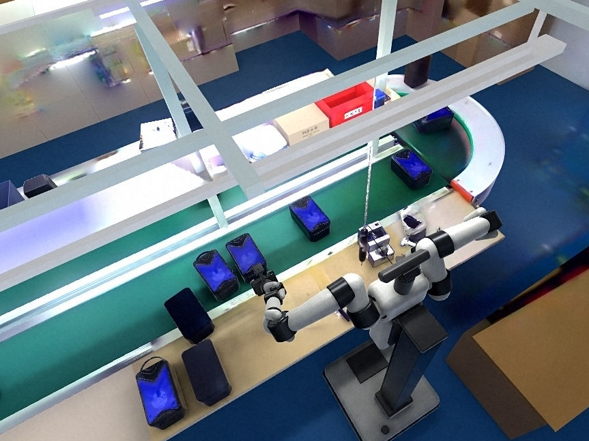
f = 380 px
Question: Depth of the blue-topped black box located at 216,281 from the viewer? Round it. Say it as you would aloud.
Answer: one hundred eighty-nine centimetres

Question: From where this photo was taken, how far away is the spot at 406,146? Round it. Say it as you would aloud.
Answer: two hundred forty-six centimetres

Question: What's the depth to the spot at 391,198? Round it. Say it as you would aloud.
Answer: two hundred twenty-two centimetres

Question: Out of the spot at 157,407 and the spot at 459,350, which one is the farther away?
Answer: the spot at 459,350

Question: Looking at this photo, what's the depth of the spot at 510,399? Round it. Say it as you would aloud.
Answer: one hundred ninety-one centimetres

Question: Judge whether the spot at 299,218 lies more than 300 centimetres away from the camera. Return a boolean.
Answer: false

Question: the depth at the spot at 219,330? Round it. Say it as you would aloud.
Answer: one hundred eighty-five centimetres

